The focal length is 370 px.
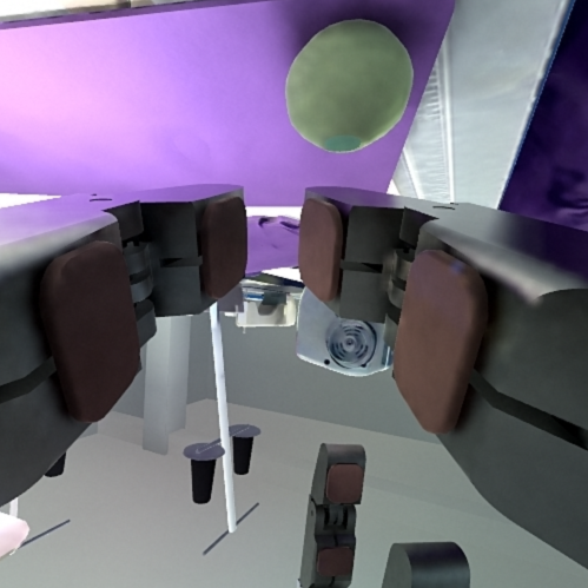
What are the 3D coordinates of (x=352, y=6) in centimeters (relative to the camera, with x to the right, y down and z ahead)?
(1.6, -8.3, 11.5)

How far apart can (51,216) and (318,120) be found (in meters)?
0.087

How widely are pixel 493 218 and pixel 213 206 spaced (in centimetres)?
6.9

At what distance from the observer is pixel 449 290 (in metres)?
0.058

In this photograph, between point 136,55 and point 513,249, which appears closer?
point 513,249

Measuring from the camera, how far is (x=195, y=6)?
115mm

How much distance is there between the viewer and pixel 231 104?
0.549 ft

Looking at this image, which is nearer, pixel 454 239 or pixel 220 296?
pixel 454 239

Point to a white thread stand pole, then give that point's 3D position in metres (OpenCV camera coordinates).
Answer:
(216, 332), at (-0.171, 0.088, 0.780)

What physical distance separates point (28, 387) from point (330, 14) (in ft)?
0.420

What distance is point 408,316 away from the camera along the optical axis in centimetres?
7.2

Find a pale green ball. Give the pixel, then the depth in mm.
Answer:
[334, 77], 114 mm

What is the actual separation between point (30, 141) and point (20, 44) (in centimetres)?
9.4

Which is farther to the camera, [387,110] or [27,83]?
[27,83]

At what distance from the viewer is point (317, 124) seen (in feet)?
0.407

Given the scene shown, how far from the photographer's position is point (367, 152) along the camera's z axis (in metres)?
0.213

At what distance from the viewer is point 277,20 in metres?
0.119

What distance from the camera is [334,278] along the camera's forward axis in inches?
4.29

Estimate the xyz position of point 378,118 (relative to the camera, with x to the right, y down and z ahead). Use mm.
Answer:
(26, -54, 122)
